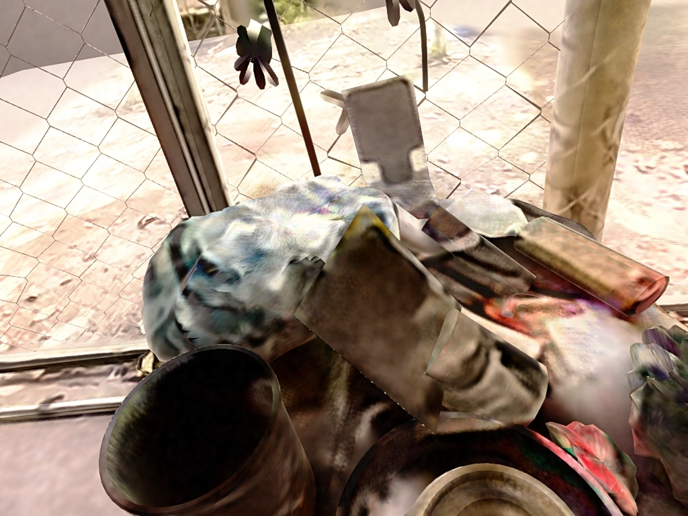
Between pixel (41, 465) and the small black can at pixel (149, 427), the more distant from the lens is pixel (41, 465).
In this photo, of pixel (162, 262) and pixel (550, 495), the one closer to the camera is pixel (550, 495).
Looking at pixel (46, 508) and pixel (482, 244), the camera sits closer to pixel (482, 244).
